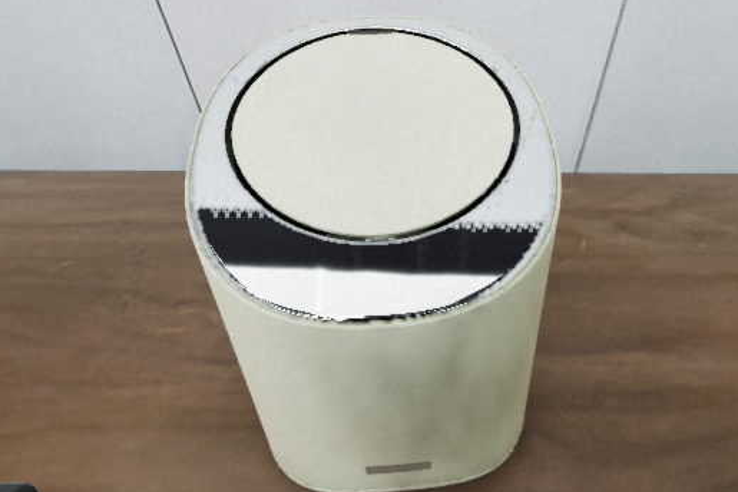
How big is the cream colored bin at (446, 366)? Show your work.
Physical size ≈ 19.9 cm
Edges: (373, 15), (373, 488)
Apparent size = 488 - 15 = 473 px
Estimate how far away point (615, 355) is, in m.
0.247
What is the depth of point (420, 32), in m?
0.177
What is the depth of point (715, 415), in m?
0.221
